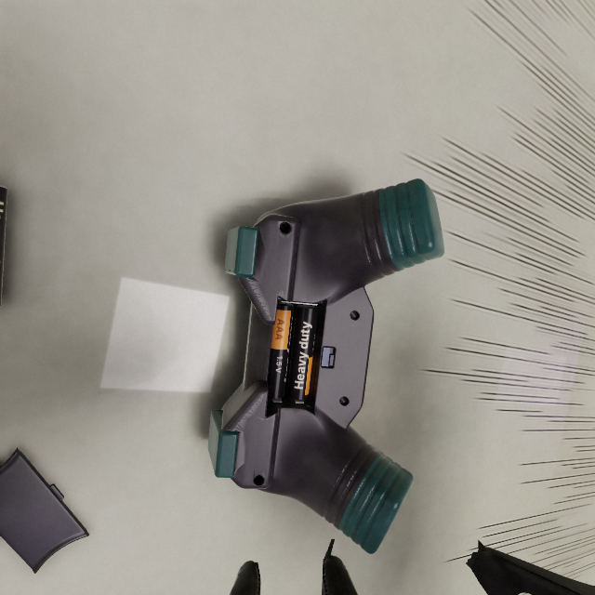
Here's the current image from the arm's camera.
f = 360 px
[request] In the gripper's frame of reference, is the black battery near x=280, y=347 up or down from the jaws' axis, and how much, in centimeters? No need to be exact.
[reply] 2 centimeters up
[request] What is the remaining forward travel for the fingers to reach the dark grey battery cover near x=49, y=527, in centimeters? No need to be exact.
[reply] about 6 centimeters
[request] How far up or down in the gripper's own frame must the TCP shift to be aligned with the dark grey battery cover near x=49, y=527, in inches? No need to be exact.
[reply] 2 inches down
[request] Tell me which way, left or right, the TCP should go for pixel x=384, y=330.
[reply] right
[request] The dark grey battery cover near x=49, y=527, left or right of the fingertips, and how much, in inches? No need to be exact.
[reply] 4 inches to the left
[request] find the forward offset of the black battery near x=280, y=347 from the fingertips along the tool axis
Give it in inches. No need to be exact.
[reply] about 3 inches
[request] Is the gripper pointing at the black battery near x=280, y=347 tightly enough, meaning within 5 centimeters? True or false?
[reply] true
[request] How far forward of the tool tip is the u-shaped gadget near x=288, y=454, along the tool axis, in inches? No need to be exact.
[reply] about 3 inches
